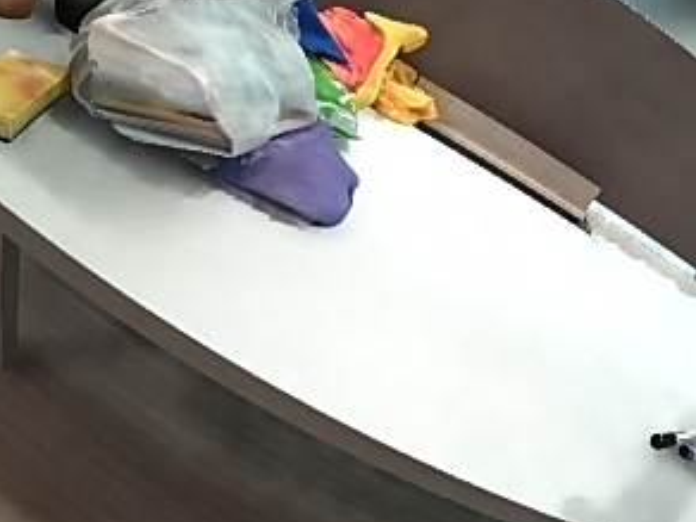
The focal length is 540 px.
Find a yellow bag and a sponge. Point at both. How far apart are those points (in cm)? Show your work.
Yellow bag: at (384, 98), depth ~ 74.3 cm
Sponge: at (8, 79), depth ~ 34.6 cm
Difference across the image ~ 30.4 cm
Depth difference = 74.3 - 34.6 = 39.7 cm
Total distance = sqrt(difference across the image**2 + depth difference**2) = sqrt(30.4**2 + 39.7**2) = 50.0 cm
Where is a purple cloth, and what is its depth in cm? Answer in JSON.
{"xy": [311, 179], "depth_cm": 43.8}
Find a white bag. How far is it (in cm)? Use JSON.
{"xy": [153, 77], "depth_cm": 34.2}
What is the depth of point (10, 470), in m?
0.710
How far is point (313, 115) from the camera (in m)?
0.452
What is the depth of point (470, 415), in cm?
36.0
